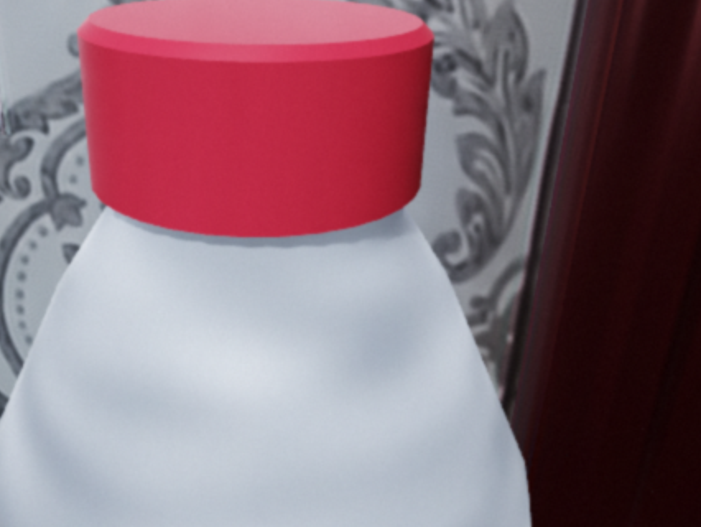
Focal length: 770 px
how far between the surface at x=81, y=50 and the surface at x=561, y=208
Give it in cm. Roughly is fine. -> 29
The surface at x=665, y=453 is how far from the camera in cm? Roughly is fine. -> 37
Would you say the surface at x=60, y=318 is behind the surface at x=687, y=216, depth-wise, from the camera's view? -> no
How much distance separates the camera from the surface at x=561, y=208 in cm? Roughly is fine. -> 33
